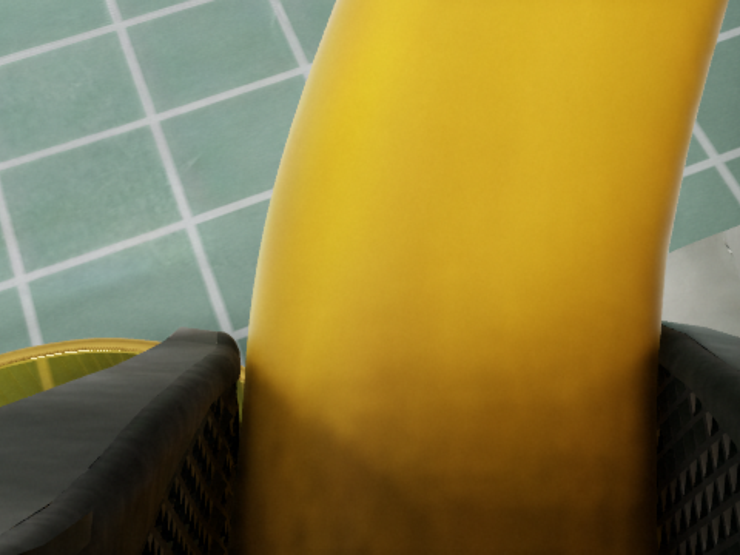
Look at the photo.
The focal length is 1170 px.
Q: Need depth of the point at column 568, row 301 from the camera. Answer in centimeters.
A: ~8.0 centimeters
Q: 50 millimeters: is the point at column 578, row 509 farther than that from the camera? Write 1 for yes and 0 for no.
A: 1
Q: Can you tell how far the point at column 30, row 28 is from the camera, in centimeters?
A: ~36.3 centimeters
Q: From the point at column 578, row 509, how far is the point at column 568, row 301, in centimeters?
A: ~1.4 centimeters
